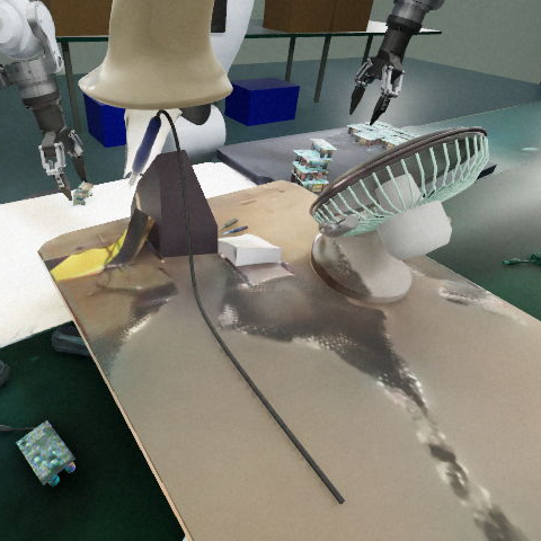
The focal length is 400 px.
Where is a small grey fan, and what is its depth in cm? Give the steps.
Pixel: (371, 187)
Edge pixels: (328, 286), (458, 127)
Apparent span = √((458 − 328)² + (286 − 127)²) = 205 px
True span ≈ 22.4 cm
Depth = focal length × true span / apparent span = 400 × 22.4 / 205 = 43.7 cm
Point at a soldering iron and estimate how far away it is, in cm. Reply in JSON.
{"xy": [149, 131], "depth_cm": 53.5}
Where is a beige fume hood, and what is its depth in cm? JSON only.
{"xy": [152, 60], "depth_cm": 42.3}
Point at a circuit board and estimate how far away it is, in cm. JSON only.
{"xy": [44, 442], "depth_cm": 39.4}
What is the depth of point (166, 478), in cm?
30.9
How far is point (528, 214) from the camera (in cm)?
91.7
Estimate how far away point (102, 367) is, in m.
0.391
